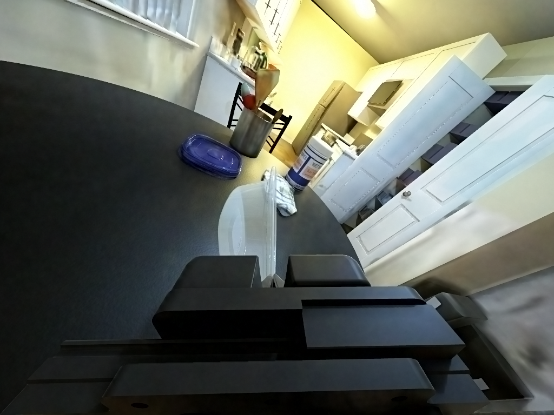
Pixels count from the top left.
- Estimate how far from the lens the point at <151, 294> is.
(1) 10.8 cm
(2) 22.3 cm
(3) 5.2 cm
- 2
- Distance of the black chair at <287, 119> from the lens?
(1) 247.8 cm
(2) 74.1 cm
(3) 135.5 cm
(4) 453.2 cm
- 3
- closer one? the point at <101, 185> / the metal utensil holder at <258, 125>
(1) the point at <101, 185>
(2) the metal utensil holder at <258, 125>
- 1
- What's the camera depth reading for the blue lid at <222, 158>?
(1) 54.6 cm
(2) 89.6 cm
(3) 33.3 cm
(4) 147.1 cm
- 1
